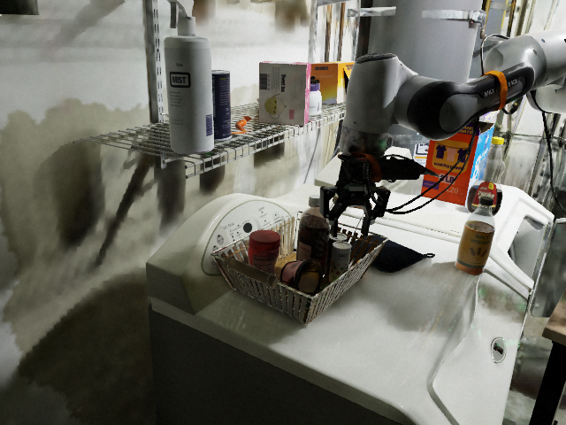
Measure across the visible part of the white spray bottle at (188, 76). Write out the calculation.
Physical span ~ 8.1 cm
Opposite edges: (165, 77), (212, 76)
Apparent span = sqrt((212 - 165)**2 + (77 - 76)**2) = 47 px
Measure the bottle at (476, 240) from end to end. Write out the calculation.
Physical span ~ 17.2 cm
Opposite edges: (468, 273), (485, 205)
Apparent span = sqrt((485 - 468)**2 + (273 - 205)**2) = 70 px
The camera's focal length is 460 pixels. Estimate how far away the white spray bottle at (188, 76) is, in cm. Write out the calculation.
Depth = focal length * physical span / apparent span = 460 * 8.1 / 47 = 79.3 cm
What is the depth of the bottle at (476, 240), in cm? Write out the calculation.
Depth = focal length * physical span / apparent span = 460 * 17.2 / 70 = 113.0 cm
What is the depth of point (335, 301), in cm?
97.1
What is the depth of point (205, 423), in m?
0.975
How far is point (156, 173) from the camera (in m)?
1.193
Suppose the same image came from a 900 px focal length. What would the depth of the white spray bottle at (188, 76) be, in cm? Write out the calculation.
Depth = focal length * physical span / apparent span = 900 * 8.1 / 47 = 155.1 cm
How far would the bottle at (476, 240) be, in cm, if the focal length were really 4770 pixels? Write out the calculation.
Depth = focal length * physical span / apparent span = 4770 * 17.2 / 70 = 1172.1 cm
